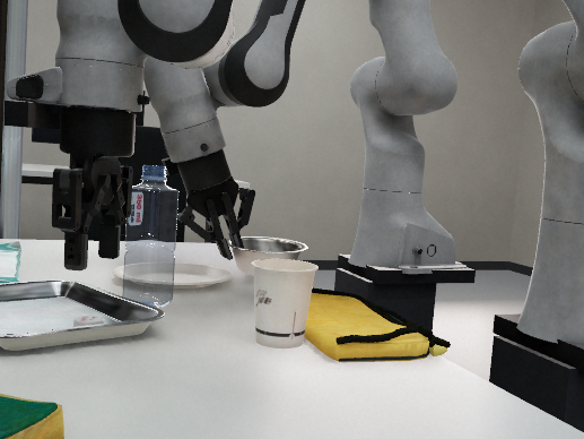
Quick one: depth of the white plate at x=197, y=273 in centimeters? Format: JSON -> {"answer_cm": 117.2}
Estimate depth: the spot at pixel x=395, y=19. Report lengths in centimeters. Format: JSON -> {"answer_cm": 121.1}
Is the steel tray at x=48, y=317 more distant from the camera than 140 cm? Format: JSON -> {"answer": false}
Which is nearer to us in this shot, the white paper cup at x=278, y=313 or the yellow towel at x=332, y=312? Format: JSON -> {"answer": "white paper cup"}
How distant is the yellow towel at x=332, y=312 from the steel tray at x=48, y=317 in centimeters? Format: JSON -> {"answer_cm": 33.6}
Do you think the spot at pixel x=189, y=37 or the plastic bottle at x=145, y=282 is closer to the camera? Format: JSON -> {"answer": "spot at pixel x=189, y=37"}
What depth would a depth sensor at the camera report for the spot at pixel x=140, y=405 in centimeters? Format: JSON -> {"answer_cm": 58.4}
